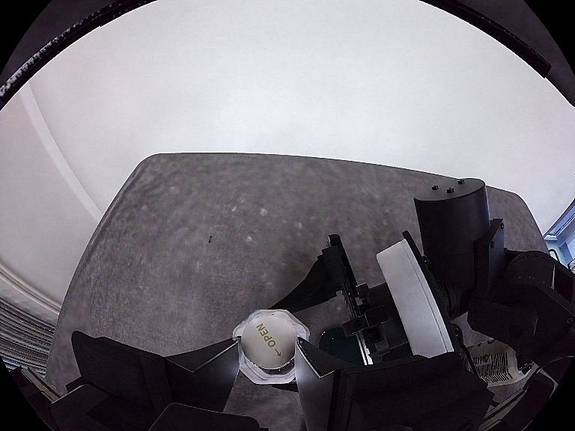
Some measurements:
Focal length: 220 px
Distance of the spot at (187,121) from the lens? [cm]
50.1
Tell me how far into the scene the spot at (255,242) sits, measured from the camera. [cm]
39.7
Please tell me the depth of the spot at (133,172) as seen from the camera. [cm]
53.1
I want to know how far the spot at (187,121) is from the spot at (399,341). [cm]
61.0
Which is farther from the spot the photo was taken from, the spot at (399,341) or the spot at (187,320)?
spot at (187,320)
